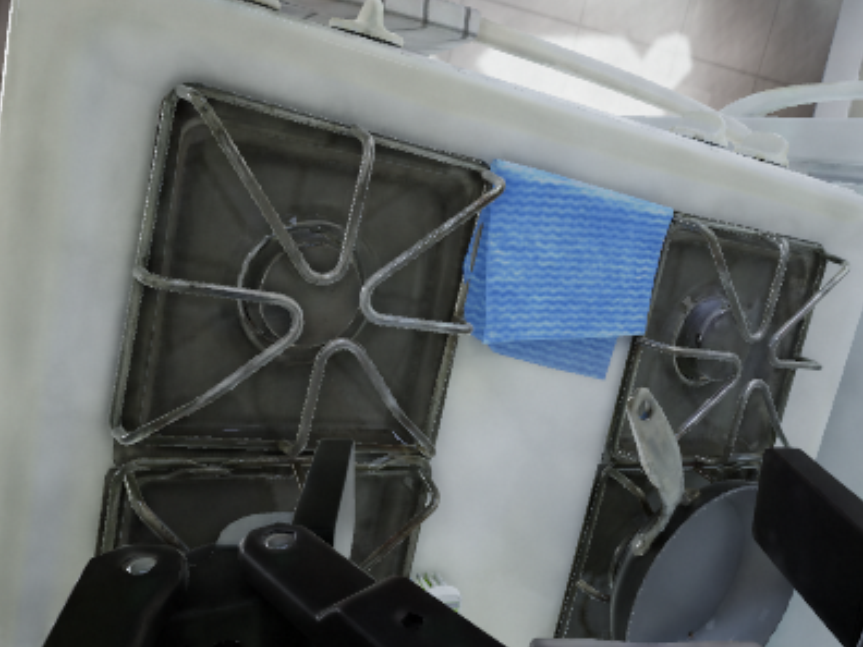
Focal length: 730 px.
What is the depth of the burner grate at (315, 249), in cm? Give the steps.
Real span ~ 21.0 cm
Opposite edges: (279, 450), (338, 122)
Span in the image = sqrt((338 - 279)**2 + (450 - 122)**2) = 333 px
Distance from the camera = focal length * real span / span in the image = 730 * 21.0 / 333 = 46.0 cm
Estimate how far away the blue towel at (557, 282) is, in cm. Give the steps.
Real span ~ 14.0 cm
Opposite edges: (535, 363), (585, 183)
Span in the image = sqrt((585 - 535)**2 + (363 - 183)**2) = 187 px
Distance from the camera = focal length * real span / span in the image = 730 * 14.0 / 187 = 54.7 cm
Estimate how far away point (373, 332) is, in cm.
51.3
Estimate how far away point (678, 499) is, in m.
0.527
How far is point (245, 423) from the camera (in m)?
0.485
